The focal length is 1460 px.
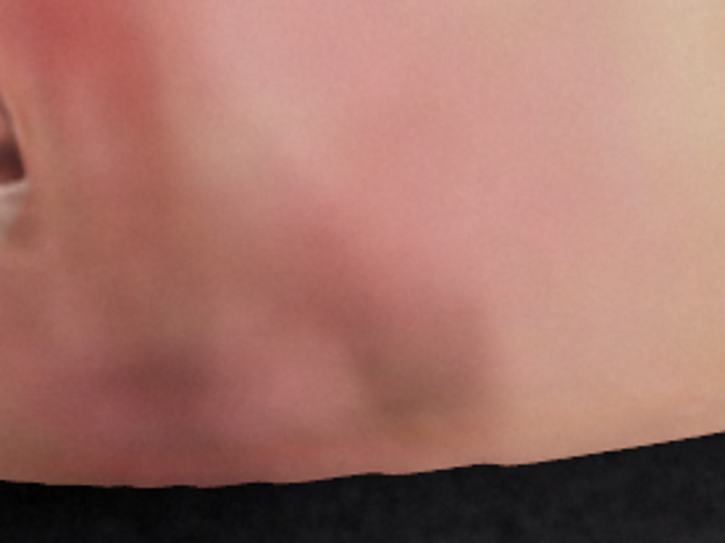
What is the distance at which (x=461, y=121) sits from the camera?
13.1 centimetres

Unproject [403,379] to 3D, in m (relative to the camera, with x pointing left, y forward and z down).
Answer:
(-0.004, 0.145, 0.011)

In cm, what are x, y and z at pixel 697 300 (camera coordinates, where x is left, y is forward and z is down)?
(-3.3, 14.5, 0.3)

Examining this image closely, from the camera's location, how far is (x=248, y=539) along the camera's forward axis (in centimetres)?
18.0

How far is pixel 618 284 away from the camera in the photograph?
0.464 ft

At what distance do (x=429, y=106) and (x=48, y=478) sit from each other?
0.211 feet

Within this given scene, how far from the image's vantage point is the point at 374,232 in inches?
5.29

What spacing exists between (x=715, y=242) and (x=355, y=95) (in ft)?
0.127

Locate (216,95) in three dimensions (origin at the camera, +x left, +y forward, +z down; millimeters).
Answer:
(13, 127, -15)

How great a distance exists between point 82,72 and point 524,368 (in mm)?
52

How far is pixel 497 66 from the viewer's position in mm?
130

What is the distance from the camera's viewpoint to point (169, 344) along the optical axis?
5.48 inches

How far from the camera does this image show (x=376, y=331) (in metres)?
0.140

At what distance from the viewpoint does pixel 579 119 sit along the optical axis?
133mm

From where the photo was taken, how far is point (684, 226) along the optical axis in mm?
140
